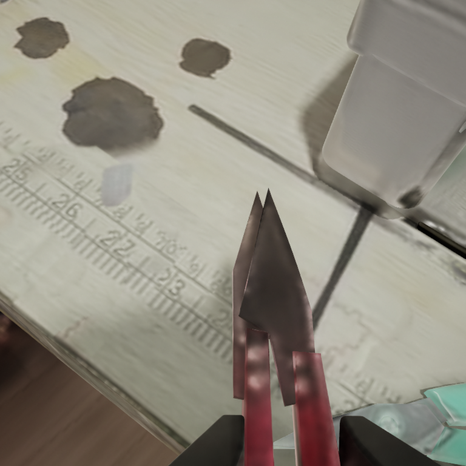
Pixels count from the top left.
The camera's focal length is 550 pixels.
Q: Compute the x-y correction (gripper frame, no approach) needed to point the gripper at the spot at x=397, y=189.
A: 47 millimetres right, 39 millimetres up
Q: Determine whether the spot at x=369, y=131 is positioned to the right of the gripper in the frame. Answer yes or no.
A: Yes
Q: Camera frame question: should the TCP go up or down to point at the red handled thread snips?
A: Up
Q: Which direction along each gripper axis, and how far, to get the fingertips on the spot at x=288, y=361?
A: 1 millimetre to the right, 12 millimetres up, 9 millimetres forward
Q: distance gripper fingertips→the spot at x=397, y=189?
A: 120 millimetres
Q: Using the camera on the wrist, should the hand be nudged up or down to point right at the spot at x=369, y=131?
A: Up
